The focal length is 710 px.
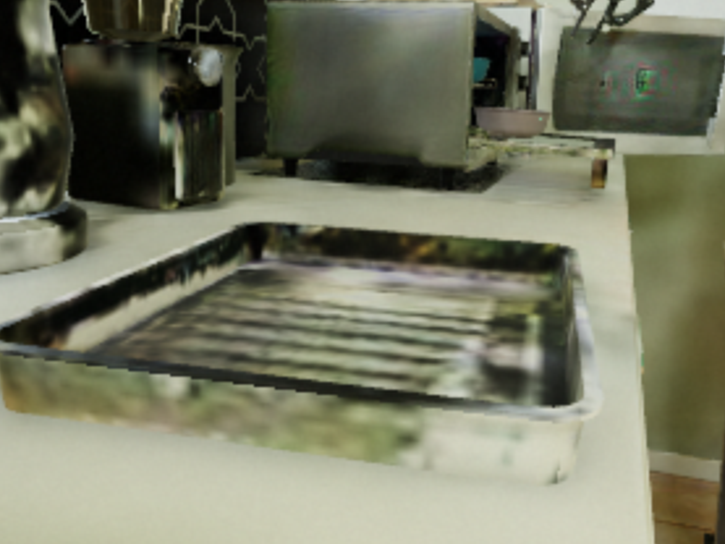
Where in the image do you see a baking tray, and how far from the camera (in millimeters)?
(490,325), 412 millimeters

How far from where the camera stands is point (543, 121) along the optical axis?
1.004 metres

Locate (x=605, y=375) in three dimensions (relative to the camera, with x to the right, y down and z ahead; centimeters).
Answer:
(12.0, 4.9, 34.9)

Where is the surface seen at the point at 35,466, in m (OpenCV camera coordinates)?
(-0.113, 0.066, 0.263)

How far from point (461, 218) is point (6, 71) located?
1.482 feet

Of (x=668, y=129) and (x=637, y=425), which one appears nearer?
(x=637, y=425)

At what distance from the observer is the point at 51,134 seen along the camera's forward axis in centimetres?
51.4

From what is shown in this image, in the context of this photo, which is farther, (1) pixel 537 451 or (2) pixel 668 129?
(2) pixel 668 129

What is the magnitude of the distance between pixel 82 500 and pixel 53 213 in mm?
349

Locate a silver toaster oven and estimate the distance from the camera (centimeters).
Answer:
(372, 126), 98.2 centimeters

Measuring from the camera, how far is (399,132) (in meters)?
0.971

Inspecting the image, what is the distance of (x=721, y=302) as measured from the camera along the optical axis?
1932 mm

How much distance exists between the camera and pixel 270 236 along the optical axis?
551mm

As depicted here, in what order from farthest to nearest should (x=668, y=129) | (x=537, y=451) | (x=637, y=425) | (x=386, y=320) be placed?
1. (x=668, y=129)
2. (x=386, y=320)
3. (x=637, y=425)
4. (x=537, y=451)

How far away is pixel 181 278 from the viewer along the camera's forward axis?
45.1 centimetres

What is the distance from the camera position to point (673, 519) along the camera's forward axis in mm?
1857

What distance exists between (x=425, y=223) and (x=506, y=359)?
379mm

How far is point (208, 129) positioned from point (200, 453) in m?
0.559

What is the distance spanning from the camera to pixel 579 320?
0.335 m
